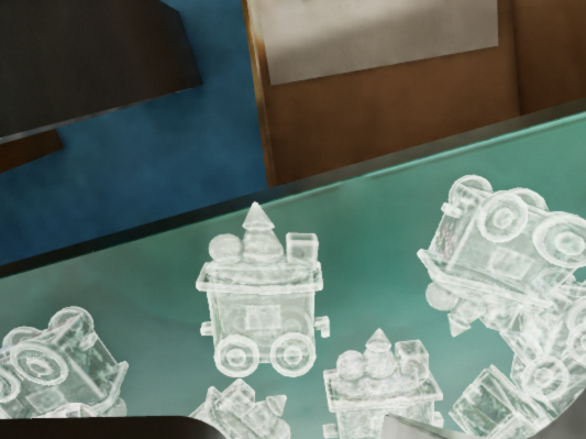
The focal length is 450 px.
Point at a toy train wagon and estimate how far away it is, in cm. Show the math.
Location: (282, 321)
Edges: (252, 203), (268, 362)
Span in the image = √((268 - 252)² + (362 - 203)²) = 160 px
Physical span ≈ 7.6 cm
Depth = focal length × physical span / span in the image = 450 × 7.6 / 160 = 21.4 cm
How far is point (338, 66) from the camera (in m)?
0.681
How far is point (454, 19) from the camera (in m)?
0.662
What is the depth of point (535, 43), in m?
0.622
